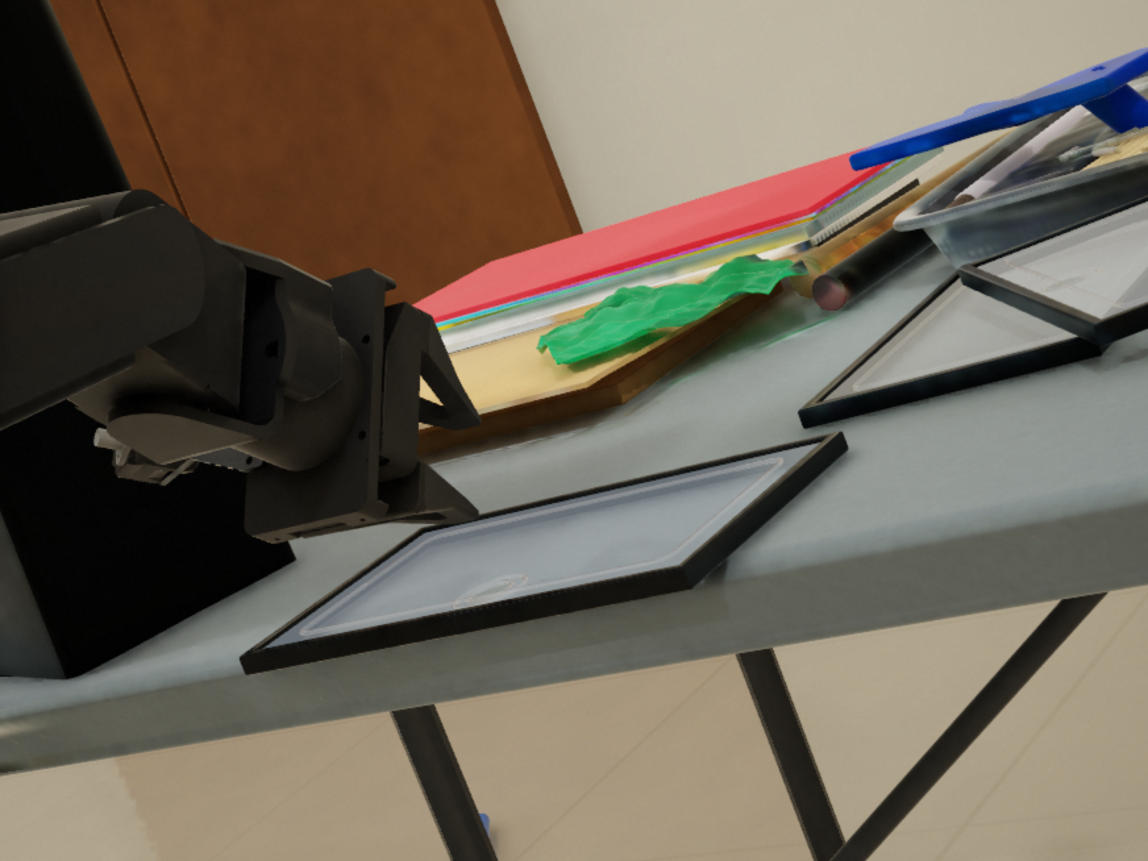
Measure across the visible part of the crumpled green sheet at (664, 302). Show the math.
Physical size ≈ 15.6 cm
Endpoints: (537, 345), (790, 260)
Apparent size = √((790 - 537)² + (345 - 260)²) = 267 px
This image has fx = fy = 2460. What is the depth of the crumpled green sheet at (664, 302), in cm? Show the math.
Depth = focal length · physical size / apparent size = 2460 · 15.6 / 267 = 143.7 cm
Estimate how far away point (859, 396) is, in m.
1.104
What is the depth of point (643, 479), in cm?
110.9
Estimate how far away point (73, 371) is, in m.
0.788
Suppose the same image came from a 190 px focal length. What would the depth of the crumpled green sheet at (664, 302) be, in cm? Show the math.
Depth = focal length · physical size / apparent size = 190 · 15.6 / 267 = 11.1 cm
